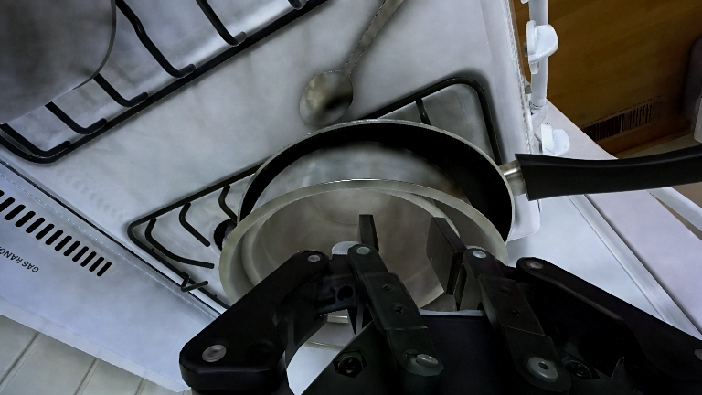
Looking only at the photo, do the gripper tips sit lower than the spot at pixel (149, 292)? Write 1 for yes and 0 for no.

0

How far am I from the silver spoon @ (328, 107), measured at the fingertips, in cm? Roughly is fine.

16 cm

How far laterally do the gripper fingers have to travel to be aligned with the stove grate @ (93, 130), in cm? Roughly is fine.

26 cm to the left

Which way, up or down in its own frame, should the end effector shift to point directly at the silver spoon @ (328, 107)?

up

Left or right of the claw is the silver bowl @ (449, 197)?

right

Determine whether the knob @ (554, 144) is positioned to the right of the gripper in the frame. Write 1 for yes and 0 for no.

1

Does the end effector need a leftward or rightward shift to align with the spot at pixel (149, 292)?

left

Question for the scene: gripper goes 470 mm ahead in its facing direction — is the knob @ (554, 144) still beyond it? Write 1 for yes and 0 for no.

0

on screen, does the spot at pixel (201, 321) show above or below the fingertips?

below

